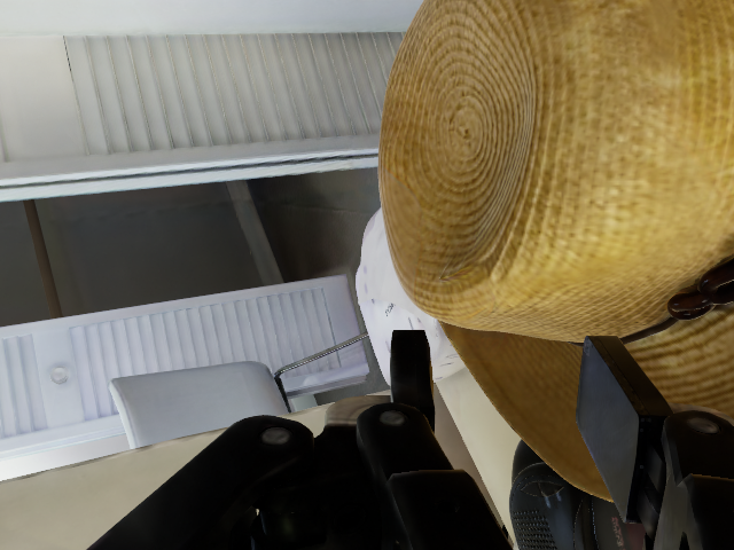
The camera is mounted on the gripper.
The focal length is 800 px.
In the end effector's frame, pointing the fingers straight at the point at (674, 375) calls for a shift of 96 mm right and 70 mm down.
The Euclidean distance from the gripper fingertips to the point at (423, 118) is 188 mm.
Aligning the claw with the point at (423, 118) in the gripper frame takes 9 mm left and 31 mm up.
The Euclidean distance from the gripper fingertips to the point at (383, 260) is 366 mm.
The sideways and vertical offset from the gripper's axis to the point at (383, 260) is 25 mm left and 88 mm down.
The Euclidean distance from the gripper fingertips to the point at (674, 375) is 187 mm.
